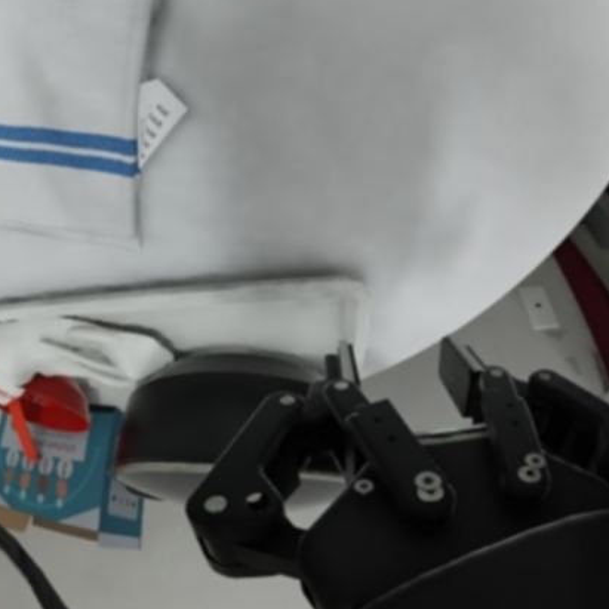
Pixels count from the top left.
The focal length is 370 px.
Question: Check whether the red pan at x=71, y=406 sits less than 500 millimeters away from the jaw tips.
a) No
b) Yes
Answer: b

Question: how much further does the gripper need to advance to be level with the white cloth at x=24, y=344
a) 83 millimeters
b) 49 millimeters
Answer: a

Question: Is the white cloth at x=24, y=344 right of the gripper or left of it?
a) right
b) left
Answer: b

Question: from the fingertips, is the surface at x=455, y=154 under 200 millimeters away
a) No
b) Yes
Answer: b

